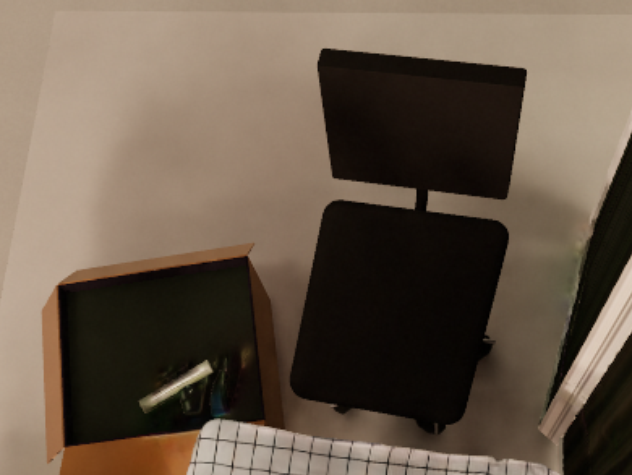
[request] How far back from the point at 337,373 is the point at 5,164 along the optical axis?
[reply] Compared with the point at 337,373, the point at 5,164 is farther from the lens by 0.79 meters.
[request] How far from the camera would you say the point at 114,355 is?
[reply] The point at 114,355 has a depth from the camera of 2.58 meters.
[request] Can you tell how far the office chair at 412,352 is from the camera?
[reply] In this image, the depth of the office chair at 412,352 is roughly 2.36 meters.
[request] Are the camera and the point at 326,271 less than 1 meter apart? Return a boolean.
[reply] False
